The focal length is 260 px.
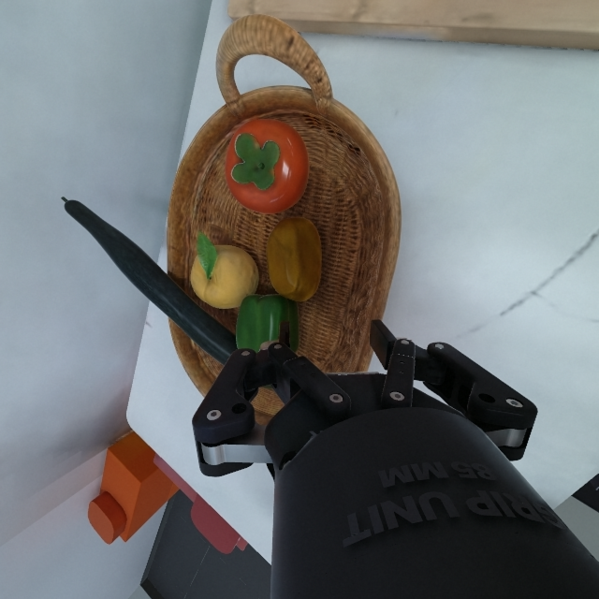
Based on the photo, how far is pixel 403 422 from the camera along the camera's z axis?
0.069 metres

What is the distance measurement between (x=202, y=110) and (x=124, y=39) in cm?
16.8

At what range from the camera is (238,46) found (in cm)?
19.0

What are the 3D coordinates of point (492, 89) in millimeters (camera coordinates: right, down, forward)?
(168, -183, 228)

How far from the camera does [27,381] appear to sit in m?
0.495

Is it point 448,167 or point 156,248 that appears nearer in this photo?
point 448,167

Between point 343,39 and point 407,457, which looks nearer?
point 407,457

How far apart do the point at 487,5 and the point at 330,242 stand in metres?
0.222

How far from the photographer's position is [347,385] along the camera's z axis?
124mm

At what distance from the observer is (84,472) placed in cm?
75.7

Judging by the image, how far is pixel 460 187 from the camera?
0.250 m

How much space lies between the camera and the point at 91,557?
3.398 ft

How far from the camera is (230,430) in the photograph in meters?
0.101

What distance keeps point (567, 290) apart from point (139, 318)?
76.2 cm

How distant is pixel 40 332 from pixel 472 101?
0.708m

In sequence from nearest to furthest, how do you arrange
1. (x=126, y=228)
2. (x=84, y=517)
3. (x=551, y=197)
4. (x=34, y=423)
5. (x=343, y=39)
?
(x=551, y=197)
(x=343, y=39)
(x=126, y=228)
(x=34, y=423)
(x=84, y=517)

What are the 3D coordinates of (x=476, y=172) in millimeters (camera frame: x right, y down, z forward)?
(165, -118, 243)
